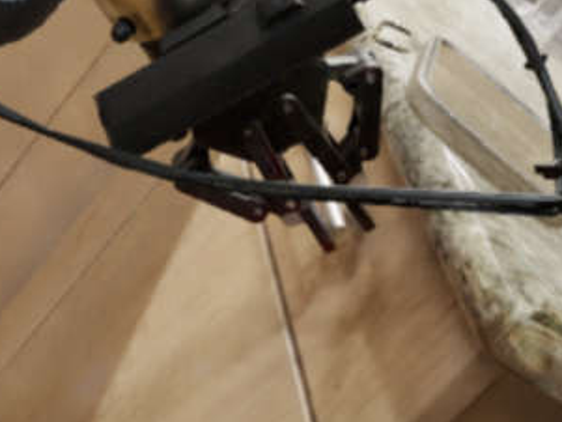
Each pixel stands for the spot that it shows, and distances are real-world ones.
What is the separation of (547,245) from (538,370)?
9.7 cm

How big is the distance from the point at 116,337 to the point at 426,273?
369mm

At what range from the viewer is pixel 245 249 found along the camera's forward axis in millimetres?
909

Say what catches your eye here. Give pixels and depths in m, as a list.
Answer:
- clear lid (518, 146): 0.784 m

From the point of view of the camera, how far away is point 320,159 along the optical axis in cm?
72.5

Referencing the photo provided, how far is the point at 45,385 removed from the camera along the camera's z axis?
3.556ft

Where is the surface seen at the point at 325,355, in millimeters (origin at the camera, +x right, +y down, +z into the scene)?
(26, 85, 759)

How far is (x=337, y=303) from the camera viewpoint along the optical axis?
2.553 ft

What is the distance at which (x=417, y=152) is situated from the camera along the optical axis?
730 mm

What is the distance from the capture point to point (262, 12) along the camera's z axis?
1.957 ft

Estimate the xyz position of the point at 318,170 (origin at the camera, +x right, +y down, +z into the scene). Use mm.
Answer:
(23, -25, 814)

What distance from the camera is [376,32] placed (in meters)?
0.766

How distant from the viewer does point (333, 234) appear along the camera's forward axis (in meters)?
0.761
